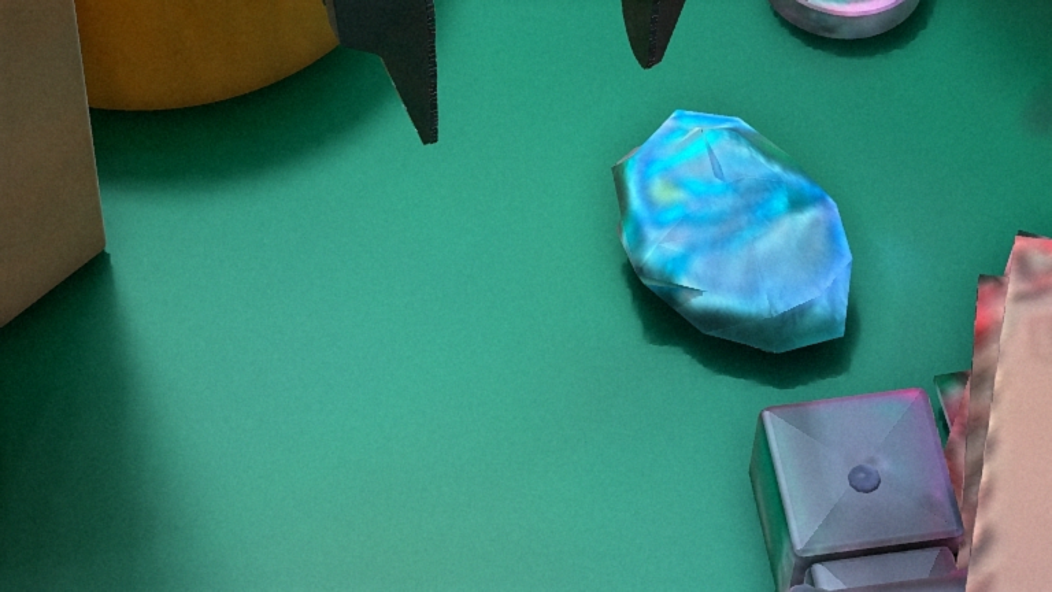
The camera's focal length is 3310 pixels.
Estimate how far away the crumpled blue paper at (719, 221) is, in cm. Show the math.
Actual size: about 5.2 cm
Edges: (644, 142), (830, 339)
Size in pixels = sqrt((830 - 644)^2 + (339 - 142)^2) = 271 px
Depth = focal length * actual size / size in pixels = 3310 * 5.2 / 271 = 63.5 cm
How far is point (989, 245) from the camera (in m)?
0.642
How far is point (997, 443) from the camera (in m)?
0.591
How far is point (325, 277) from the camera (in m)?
0.633
